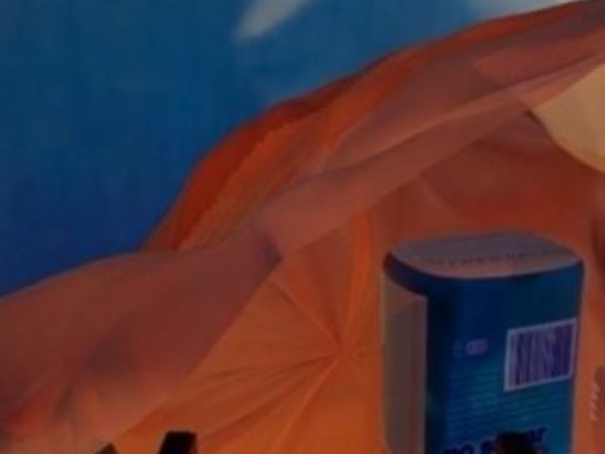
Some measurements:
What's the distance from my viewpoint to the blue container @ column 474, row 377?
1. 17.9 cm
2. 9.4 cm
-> 1. 17.9 cm
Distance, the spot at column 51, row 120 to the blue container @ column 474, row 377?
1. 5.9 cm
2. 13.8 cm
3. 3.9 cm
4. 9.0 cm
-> 2. 13.8 cm
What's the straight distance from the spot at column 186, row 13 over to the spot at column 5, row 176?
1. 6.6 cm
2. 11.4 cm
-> 1. 6.6 cm
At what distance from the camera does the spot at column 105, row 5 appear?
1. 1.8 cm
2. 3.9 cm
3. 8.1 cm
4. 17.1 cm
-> 4. 17.1 cm
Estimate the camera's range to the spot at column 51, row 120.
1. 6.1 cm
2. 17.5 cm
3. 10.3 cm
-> 2. 17.5 cm
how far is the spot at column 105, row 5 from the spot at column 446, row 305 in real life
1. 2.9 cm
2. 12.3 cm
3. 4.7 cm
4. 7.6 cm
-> 2. 12.3 cm
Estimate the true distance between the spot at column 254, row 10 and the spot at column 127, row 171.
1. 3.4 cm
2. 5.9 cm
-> 2. 5.9 cm
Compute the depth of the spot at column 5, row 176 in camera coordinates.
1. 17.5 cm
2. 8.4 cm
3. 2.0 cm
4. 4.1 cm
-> 1. 17.5 cm
